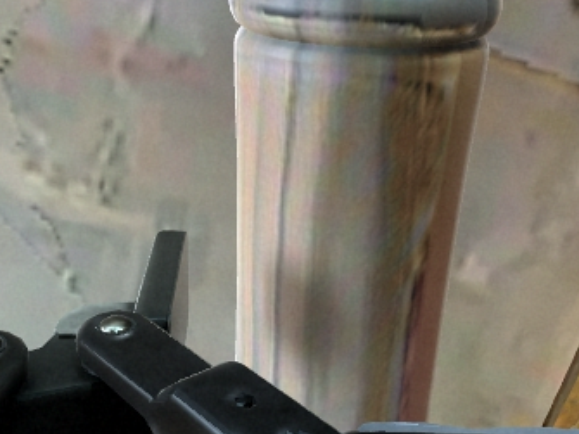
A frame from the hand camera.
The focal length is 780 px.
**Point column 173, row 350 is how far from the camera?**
approximately 10.8 cm

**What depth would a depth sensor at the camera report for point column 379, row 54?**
approximately 14.3 cm

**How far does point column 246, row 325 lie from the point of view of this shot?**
approximately 18.0 cm

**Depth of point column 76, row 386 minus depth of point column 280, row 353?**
approximately -6.3 cm

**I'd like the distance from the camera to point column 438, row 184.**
approximately 15.8 cm

